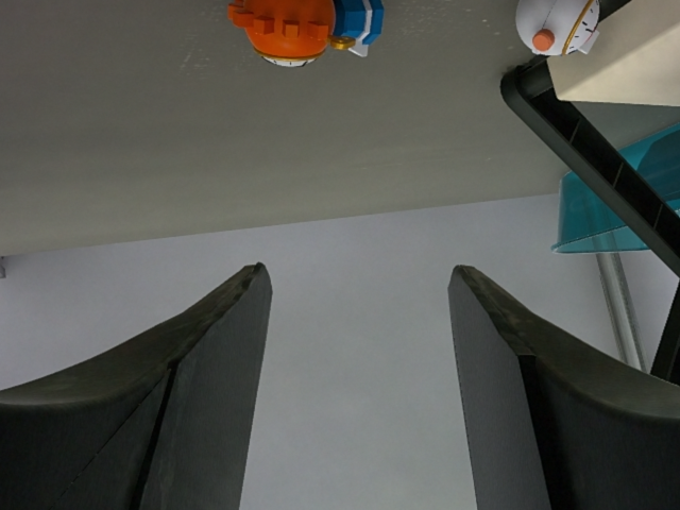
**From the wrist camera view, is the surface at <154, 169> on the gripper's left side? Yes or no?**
yes

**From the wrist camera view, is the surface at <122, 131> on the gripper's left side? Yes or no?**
yes

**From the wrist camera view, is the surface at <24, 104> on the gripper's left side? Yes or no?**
yes

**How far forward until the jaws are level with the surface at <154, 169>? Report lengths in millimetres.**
170 mm

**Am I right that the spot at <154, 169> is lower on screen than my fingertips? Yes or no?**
no

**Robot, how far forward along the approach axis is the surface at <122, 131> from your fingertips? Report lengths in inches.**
5.5 in

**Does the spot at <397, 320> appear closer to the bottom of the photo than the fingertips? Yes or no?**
yes

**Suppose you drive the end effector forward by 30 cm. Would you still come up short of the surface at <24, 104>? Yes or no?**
no

